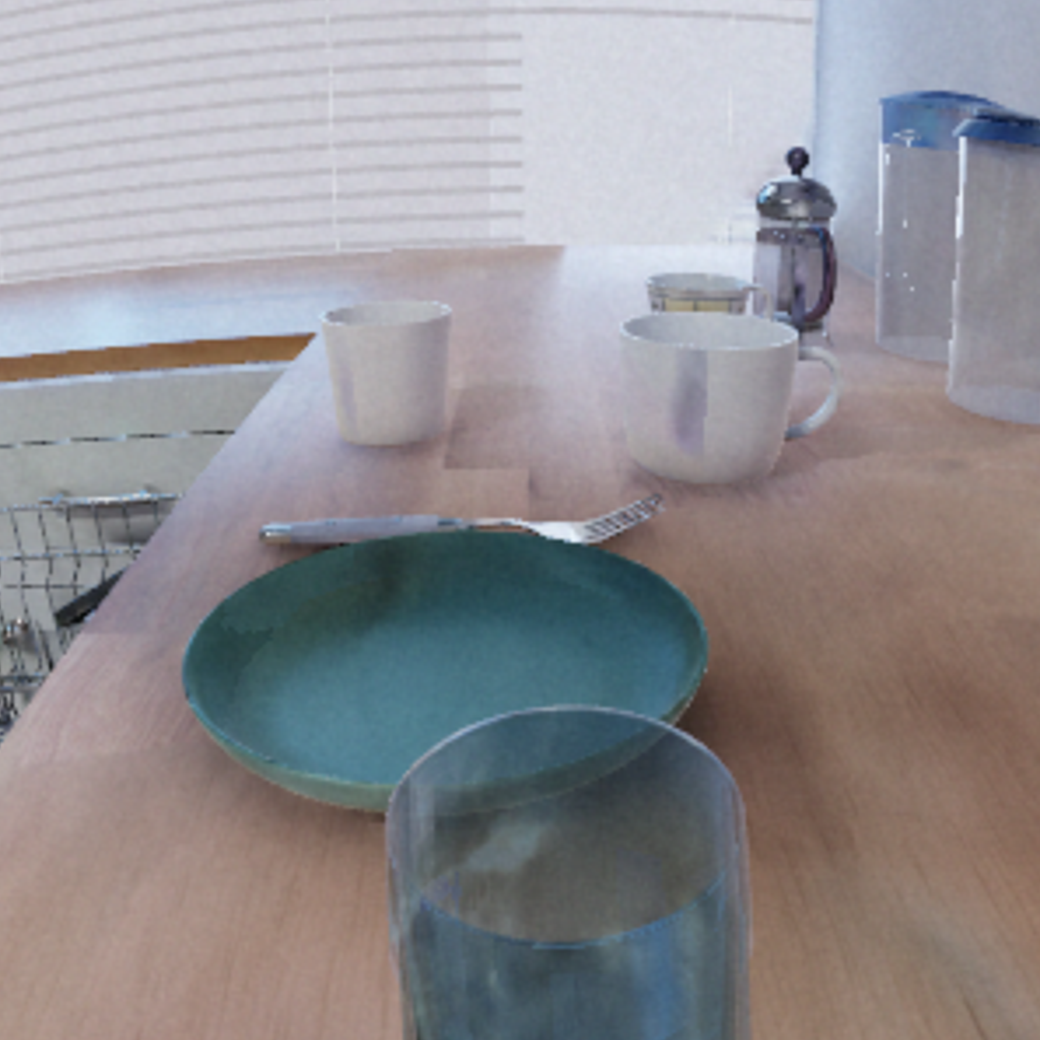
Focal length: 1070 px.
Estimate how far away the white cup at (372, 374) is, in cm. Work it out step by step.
Physical size ≈ 7.4 cm
Edge pixels: (329, 374), (447, 374)
Size in the image = 447 - 329 = 118 px
Distance = focal length * physical size / size in the image = 1070 * 7.4 / 118 = 67.1 cm
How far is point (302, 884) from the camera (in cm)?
30.0
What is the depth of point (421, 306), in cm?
68.5
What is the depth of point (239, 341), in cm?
100.0
